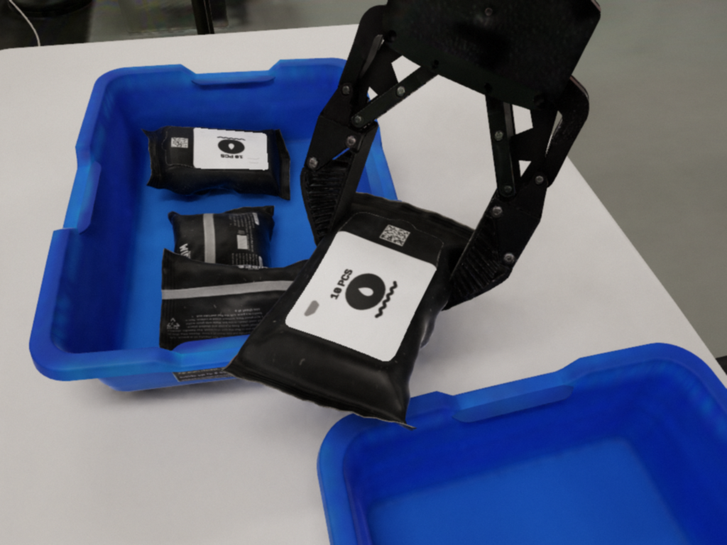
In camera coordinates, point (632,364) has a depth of 33.3 cm.
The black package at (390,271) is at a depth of 27.9 cm.
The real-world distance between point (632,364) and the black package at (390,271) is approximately 16.4 cm.
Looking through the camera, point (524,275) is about 47.7 cm away.
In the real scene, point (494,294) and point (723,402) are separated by 18.1 cm, point to point.
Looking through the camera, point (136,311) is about 43.6 cm away.
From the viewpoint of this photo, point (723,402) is 31.8 cm away.
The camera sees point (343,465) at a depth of 28.9 cm.
